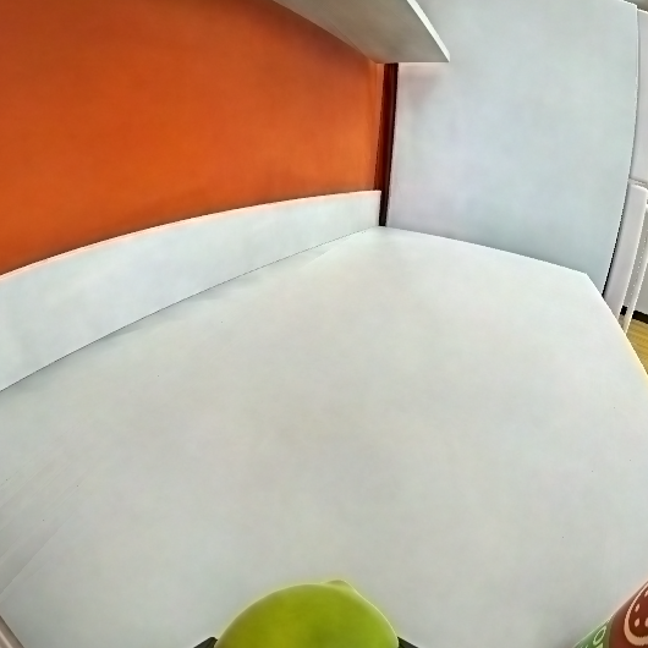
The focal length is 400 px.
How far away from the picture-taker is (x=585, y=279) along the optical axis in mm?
824

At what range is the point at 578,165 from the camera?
0.836 meters

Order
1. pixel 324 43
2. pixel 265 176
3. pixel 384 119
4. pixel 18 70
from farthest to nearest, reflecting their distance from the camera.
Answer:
pixel 384 119 → pixel 324 43 → pixel 265 176 → pixel 18 70

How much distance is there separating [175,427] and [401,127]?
3.404ft

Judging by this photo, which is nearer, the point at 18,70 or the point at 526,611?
the point at 526,611

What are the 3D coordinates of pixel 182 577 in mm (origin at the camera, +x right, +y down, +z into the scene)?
(-69, 124, 158)

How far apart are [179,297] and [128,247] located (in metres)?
0.110

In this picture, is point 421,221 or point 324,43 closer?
point 324,43

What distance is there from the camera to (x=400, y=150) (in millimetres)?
1048

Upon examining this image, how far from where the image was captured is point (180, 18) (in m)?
0.377

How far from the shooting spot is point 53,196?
31.4 centimetres

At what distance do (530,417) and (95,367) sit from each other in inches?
15.71

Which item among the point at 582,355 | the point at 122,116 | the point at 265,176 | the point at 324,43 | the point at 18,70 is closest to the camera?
the point at 18,70

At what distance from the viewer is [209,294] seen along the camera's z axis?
52.6 centimetres

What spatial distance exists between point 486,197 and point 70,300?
3.275 feet

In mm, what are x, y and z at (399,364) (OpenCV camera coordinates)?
(72, 38, 373)

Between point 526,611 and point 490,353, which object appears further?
point 490,353

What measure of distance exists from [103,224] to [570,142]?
3.441 feet

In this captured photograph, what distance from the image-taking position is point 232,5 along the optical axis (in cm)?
44.2

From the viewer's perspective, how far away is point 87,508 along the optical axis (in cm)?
18.7

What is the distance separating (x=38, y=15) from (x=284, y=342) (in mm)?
428

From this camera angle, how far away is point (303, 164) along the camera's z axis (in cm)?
72.6

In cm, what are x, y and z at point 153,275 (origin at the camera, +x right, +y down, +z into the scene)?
(-20.3, -6.2, 44.6)
